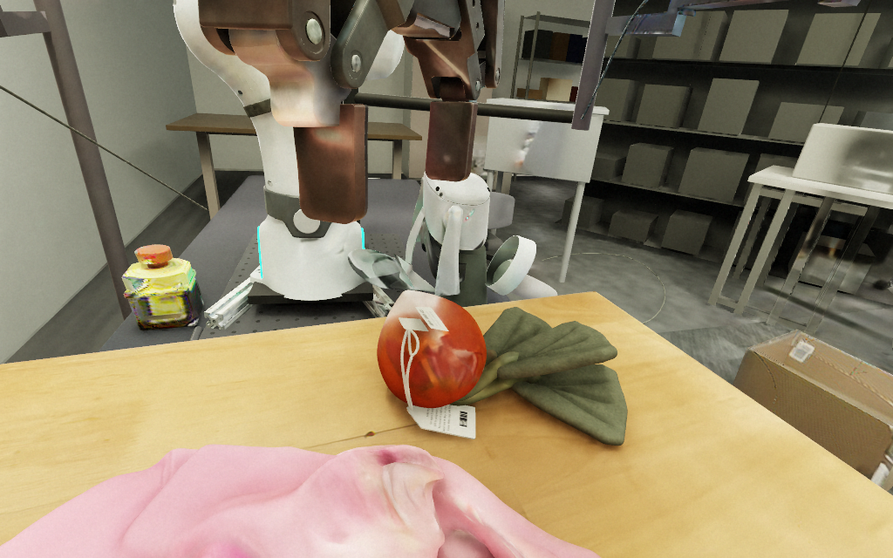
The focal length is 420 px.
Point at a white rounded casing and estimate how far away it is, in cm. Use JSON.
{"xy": [459, 227], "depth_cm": 53.0}
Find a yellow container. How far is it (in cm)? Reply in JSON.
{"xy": [155, 304], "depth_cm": 56.4}
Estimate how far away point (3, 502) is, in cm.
21.5
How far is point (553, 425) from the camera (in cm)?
29.3
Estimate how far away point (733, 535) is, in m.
0.228
